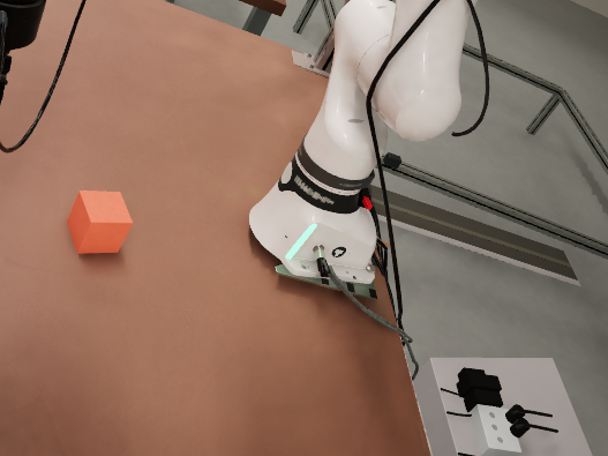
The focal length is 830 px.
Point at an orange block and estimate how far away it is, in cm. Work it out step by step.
Location: (107, 223)
Edge pixels: (99, 191), (99, 252)
Size in the image = 252 - 191 = 61 px
Real size: about 8.3 cm
Depth = focal length * real size / size in the image = 830 * 8.3 / 61 = 112.9 cm
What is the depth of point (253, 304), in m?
1.192
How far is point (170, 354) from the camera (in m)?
1.053
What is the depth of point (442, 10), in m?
1.019
